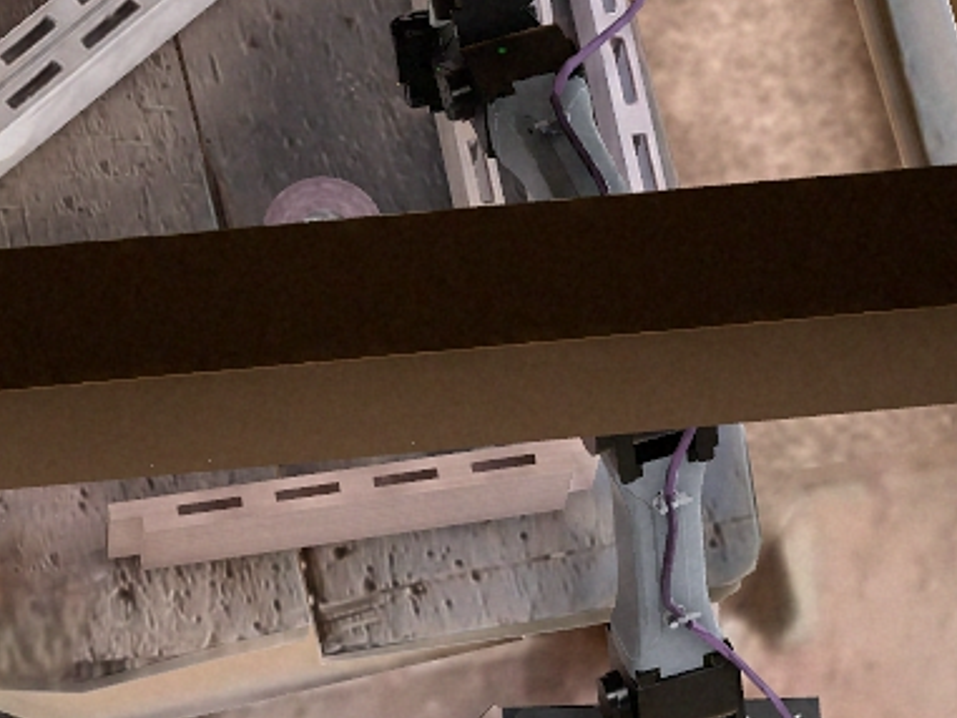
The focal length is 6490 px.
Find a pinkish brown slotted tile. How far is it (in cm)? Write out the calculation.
Position in the image: (388, 510)
Opposite edges: (105, 540), (597, 468)
Apparent span = √((597 − 105)² + (540 − 468)²) = 497 px
Physical span ≈ 33.1 cm
Depth = focal length × physical span ÷ apparent span = 6490 × 33.1 ÷ 497 = 432.2 cm
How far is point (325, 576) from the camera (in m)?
4.330
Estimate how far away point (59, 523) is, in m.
4.341
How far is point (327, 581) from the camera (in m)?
4.329
